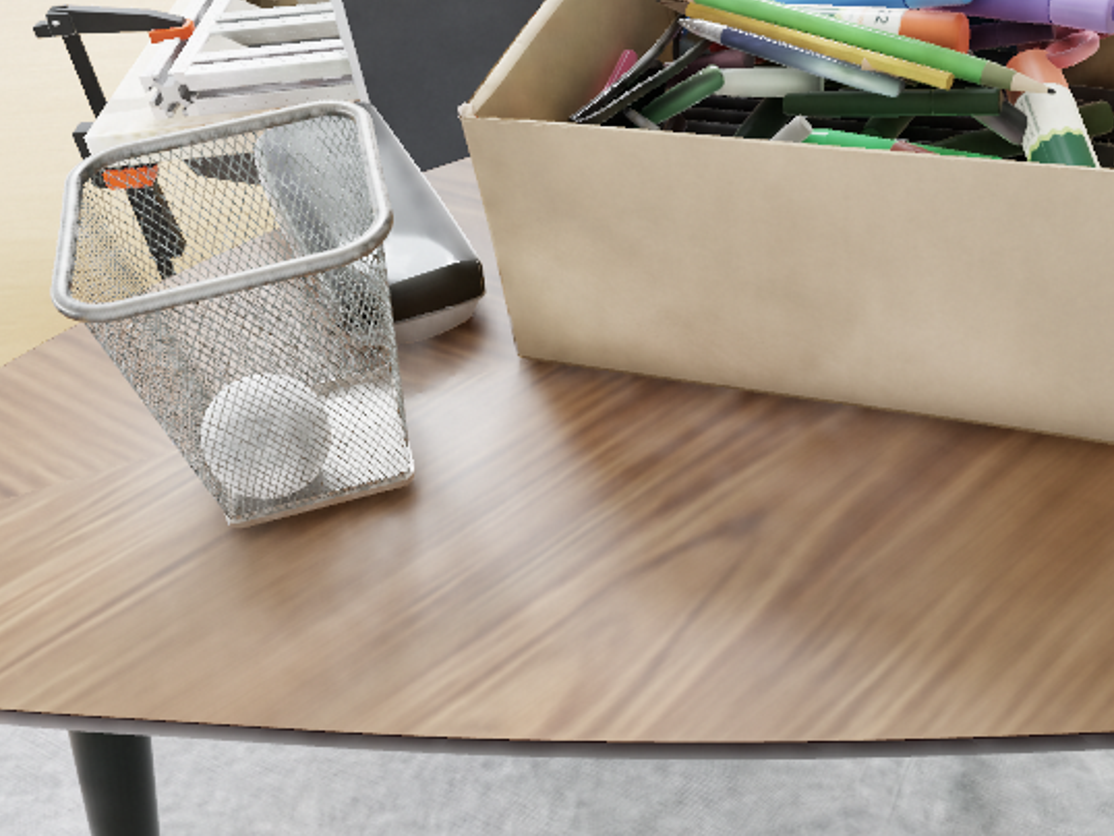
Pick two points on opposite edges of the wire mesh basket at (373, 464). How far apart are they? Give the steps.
Physical size ≈ 13.4 cm
Opposite edges: (194, 128), (279, 519)
Size in pixels = sqrt((279 - 194)^2 + (519 - 128)^2) = 400 px
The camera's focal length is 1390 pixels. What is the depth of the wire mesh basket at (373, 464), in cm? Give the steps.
Depth = focal length * physical size / size in pixels = 1390 * 13.4 / 400 = 46.6 cm
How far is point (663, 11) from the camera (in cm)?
63.1
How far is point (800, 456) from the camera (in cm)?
48.2
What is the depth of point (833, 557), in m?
0.445
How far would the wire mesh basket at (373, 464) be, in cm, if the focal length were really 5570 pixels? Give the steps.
Depth = focal length * physical size / size in pixels = 5570 * 13.4 / 400 = 186.6 cm
